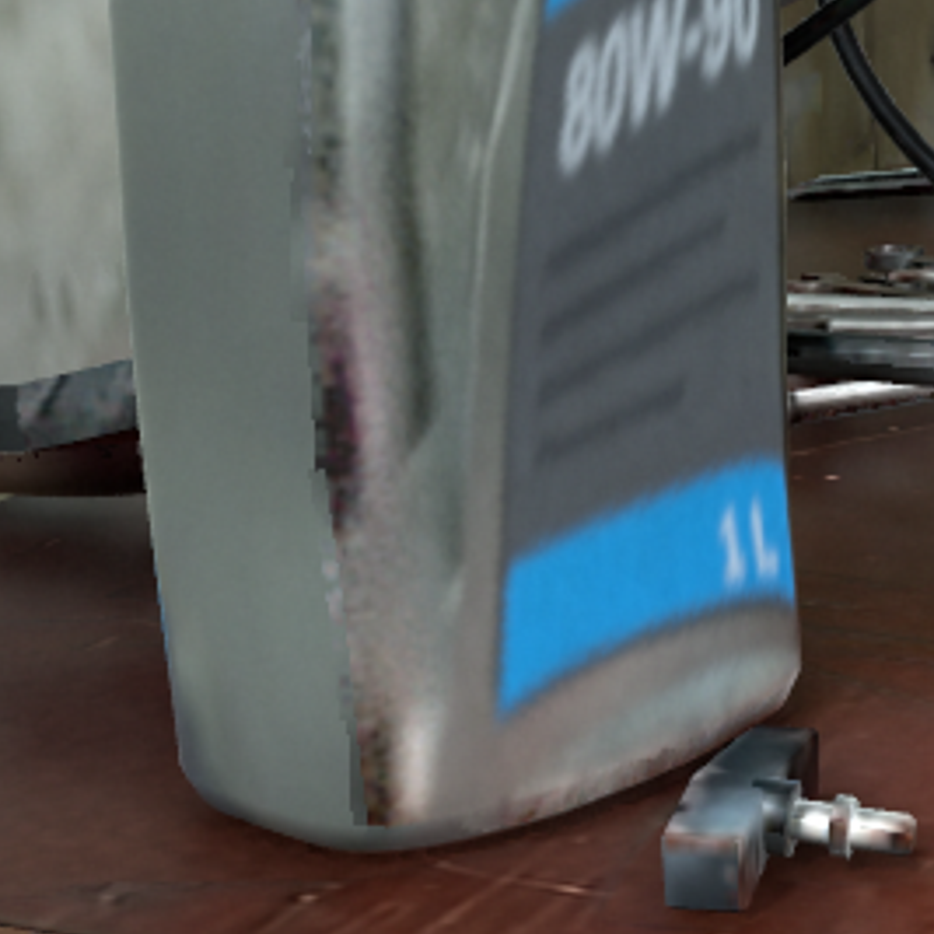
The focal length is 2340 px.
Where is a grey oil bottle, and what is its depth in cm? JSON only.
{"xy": [508, 337], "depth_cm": 33.0}
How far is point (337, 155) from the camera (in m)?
0.309
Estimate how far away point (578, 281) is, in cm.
33.8
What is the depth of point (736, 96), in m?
0.355
